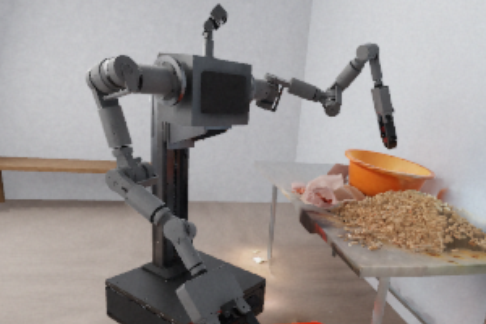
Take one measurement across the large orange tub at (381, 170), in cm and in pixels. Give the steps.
Real size ≈ 46.3 cm
Opposite edges: (348, 173), (435, 173)
Size in the image = 435 − 348 = 87 px
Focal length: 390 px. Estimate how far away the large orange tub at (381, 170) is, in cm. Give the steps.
Depth = focal length × real size / size in the image = 390 × 46.3 / 87 = 207.6 cm
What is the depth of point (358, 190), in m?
2.098
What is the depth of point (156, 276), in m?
1.794
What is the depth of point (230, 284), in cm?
115.5
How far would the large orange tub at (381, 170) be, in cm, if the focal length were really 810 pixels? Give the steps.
Depth = focal length × real size / size in the image = 810 × 46.3 / 87 = 431.1 cm
